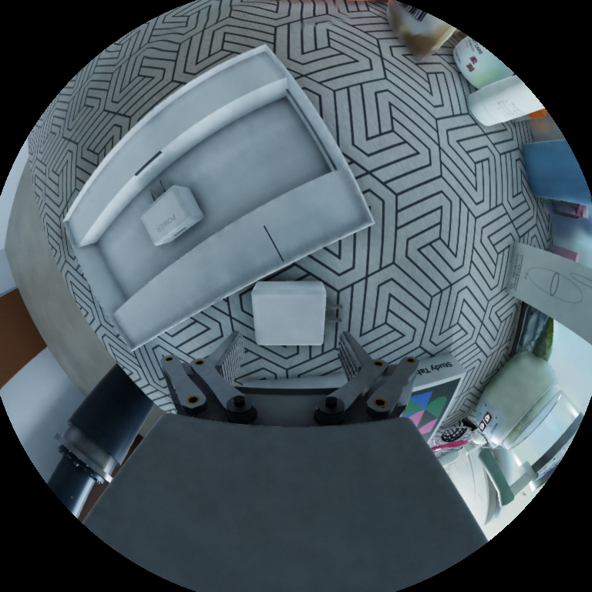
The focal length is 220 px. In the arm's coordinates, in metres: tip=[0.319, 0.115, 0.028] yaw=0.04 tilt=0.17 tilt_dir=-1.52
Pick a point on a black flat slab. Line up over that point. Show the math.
Black flat slab: at (513, 350)
Where the gripper would land: (291, 325)
Offset right in the image ≈ 0.365 m
Offset up in the image ≈ -0.063 m
Image right, in the arm's axes = (cos(yaw), sin(yaw)) = (cos(0.04), sin(0.04)) = (0.999, 0.040)
Image up, in the arm's axes = (-sin(yaw), cos(yaw)) = (-0.040, 0.999)
Move = offset right * image right + offset up * image up = 0.365 * (0.999, 0.040) + (-0.063) * (-0.040, 0.999) = (0.367, -0.048) m
Goal = tip + move = (0.319, 0.115) + (0.367, -0.048) = (0.686, 0.067) m
Length of the move = sqrt(0.367^2 + (-0.048)^2) = 0.370 m
Lined up before the move (within 0.02 m)? 0.370 >= 0.02, so no
